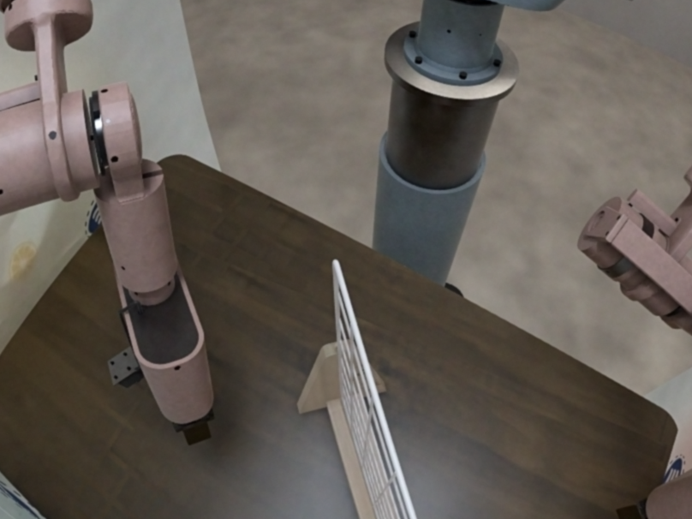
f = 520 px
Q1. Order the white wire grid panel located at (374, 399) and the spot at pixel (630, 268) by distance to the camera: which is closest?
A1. The white wire grid panel located at (374, 399).

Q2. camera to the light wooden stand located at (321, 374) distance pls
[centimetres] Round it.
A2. Approx. 56cm.

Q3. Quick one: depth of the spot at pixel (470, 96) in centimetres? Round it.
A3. Approx. 62cm.

